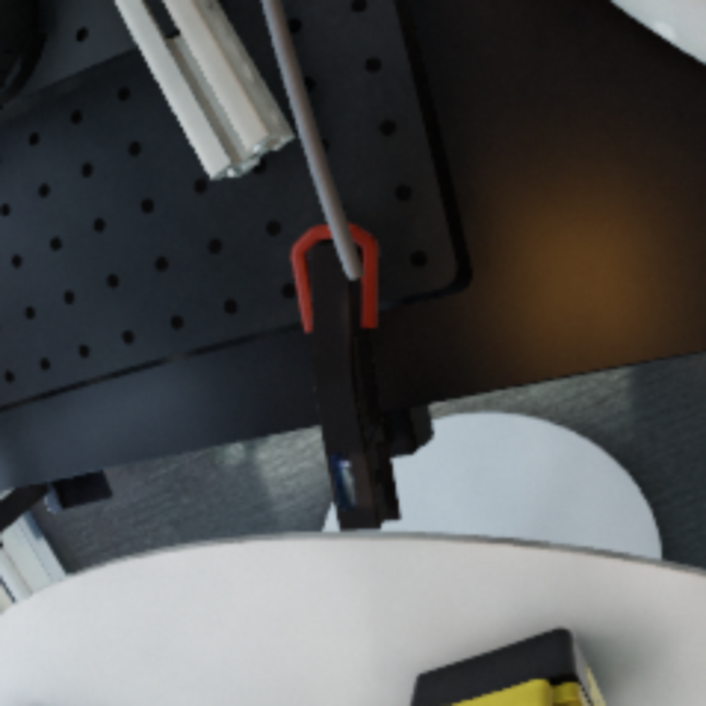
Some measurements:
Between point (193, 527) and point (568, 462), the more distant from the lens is point (193, 527).
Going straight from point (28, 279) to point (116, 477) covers 112.7 cm.
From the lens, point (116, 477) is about 131.8 cm away.
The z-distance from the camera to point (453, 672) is 27.4 cm.
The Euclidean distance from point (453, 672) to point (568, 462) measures 86.7 cm.
